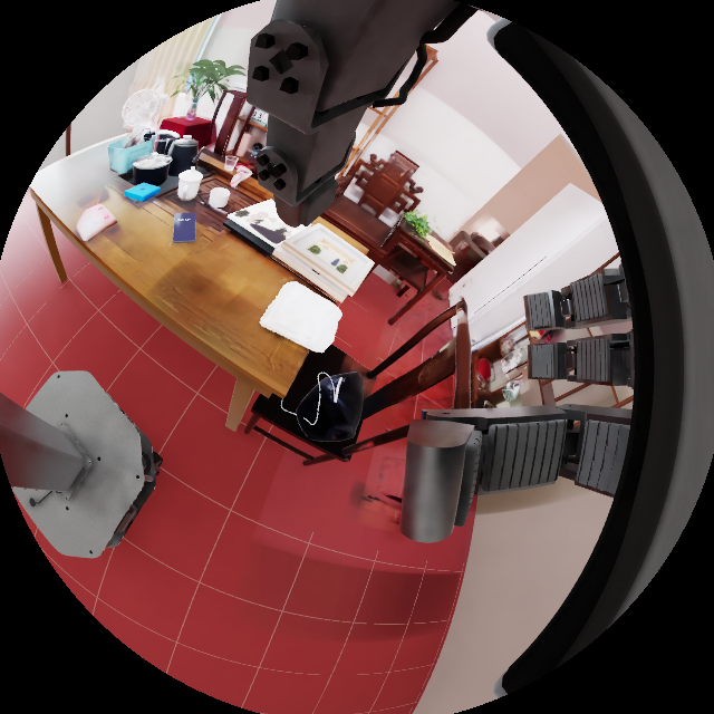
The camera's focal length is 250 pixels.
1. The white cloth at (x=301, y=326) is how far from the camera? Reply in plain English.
That's 63.3 cm.
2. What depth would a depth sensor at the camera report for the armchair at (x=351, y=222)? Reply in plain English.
That's 155.6 cm.
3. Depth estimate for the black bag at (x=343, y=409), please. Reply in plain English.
78.3 cm.
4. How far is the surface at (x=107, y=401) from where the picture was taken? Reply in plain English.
Roughly 51.2 cm from the viewpoint.
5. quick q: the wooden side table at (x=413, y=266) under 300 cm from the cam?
yes
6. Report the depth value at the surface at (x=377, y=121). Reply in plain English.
It's about 112.0 cm away.
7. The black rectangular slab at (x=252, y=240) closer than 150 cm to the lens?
yes
